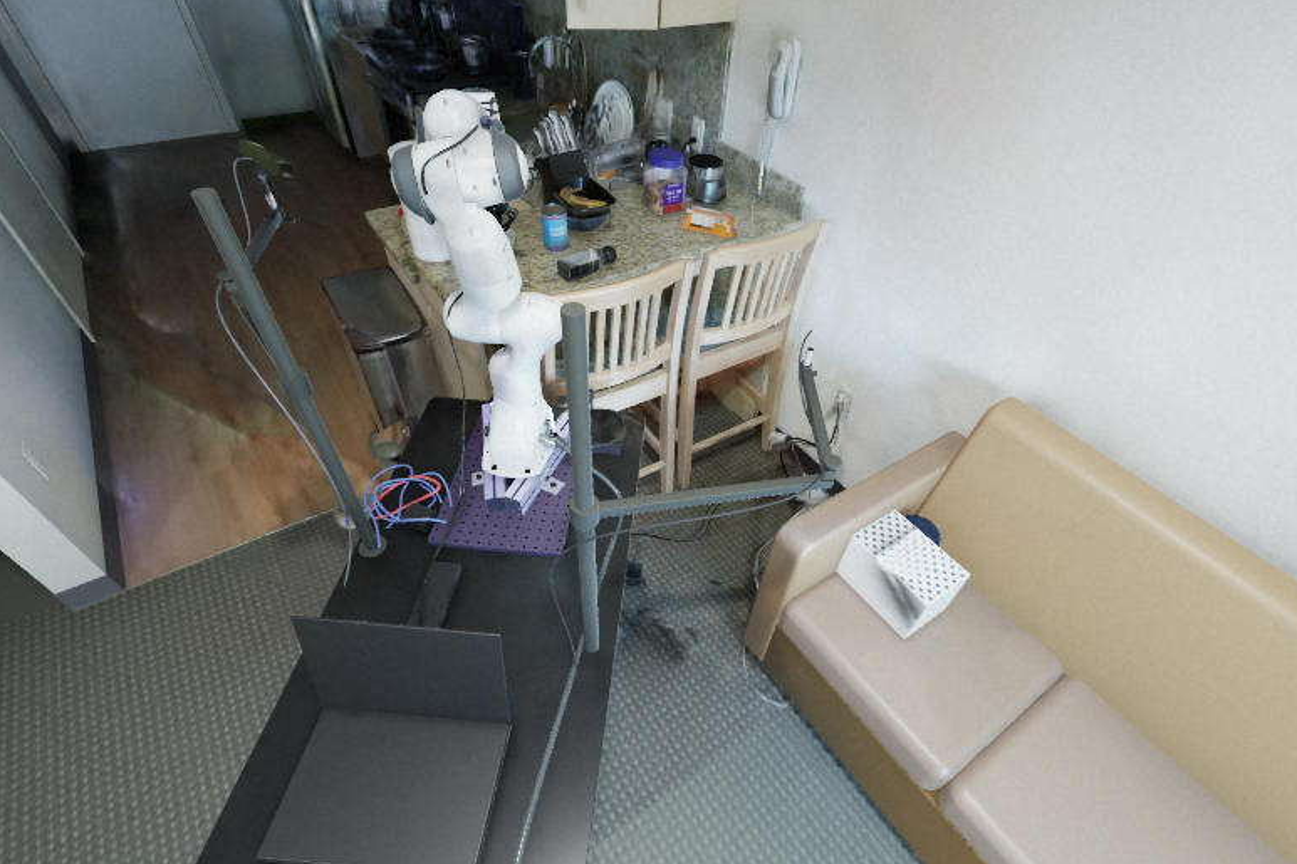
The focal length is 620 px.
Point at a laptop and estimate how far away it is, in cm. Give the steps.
Position in the image: (410, 791)
Edges: (309, 740), (503, 759)
Size in the image = √((503 - 309)² + (759 - 740)²) = 195 px
Actual size ≈ 34.0 cm
Depth = focal length × actual size / size in the image = 620 × 34.0 / 195 = 108.1 cm
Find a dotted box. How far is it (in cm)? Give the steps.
Position in the image: (918, 574)
Edges: (860, 530), (941, 611)
Size in the image = √((941 - 860)² + (611 - 530)²) = 115 px
Actual size ≈ 28.7 cm
Depth = focal length × actual size / size in the image = 620 × 28.7 / 115 = 154.7 cm
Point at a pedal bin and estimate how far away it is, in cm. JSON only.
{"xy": [375, 296], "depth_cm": 219.1}
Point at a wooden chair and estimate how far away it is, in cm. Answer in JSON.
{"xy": [725, 324], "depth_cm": 204.9}
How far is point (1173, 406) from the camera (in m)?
1.41
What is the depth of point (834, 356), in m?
2.23
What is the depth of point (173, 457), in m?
2.49
